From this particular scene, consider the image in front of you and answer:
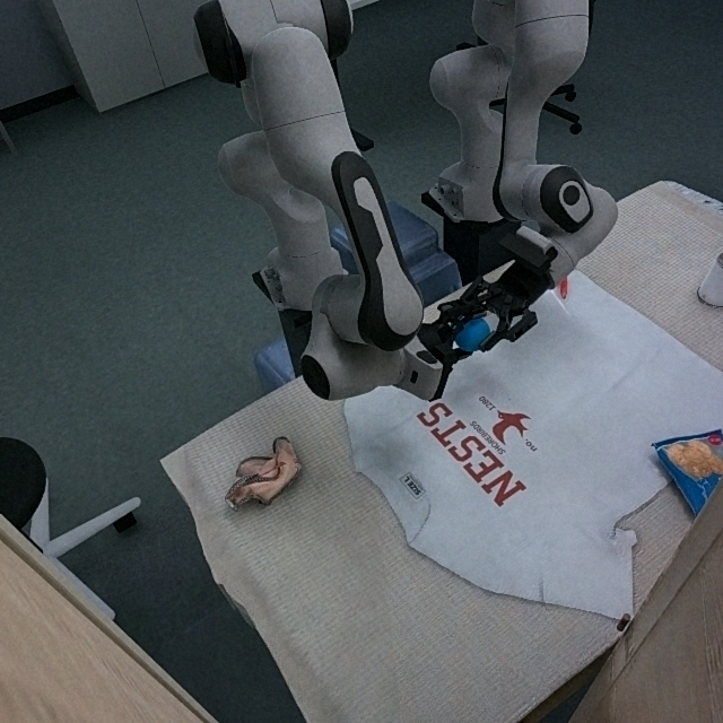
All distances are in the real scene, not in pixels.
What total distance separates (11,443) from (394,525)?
3.606 ft

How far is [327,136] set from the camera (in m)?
0.78

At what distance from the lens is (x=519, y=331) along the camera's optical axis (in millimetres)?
1058

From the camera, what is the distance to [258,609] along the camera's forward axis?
958mm

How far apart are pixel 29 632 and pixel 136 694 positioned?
0.11m

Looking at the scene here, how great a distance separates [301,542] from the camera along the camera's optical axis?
1.03 metres

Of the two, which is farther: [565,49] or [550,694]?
[565,49]

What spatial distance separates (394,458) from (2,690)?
3.304 feet

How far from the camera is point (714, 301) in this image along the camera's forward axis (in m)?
1.28

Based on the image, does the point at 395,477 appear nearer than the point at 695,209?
Yes

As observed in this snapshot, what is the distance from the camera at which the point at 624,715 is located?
2.618 feet

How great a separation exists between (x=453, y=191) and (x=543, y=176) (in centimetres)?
52.4

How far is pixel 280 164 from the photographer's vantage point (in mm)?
814

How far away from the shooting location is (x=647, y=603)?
2.374 feet

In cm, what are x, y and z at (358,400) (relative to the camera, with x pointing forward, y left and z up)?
(121.3, 0.5, -7.5)

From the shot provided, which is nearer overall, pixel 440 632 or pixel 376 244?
pixel 376 244

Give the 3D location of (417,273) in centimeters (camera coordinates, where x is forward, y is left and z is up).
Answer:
(152.5, -13.6, 21.3)
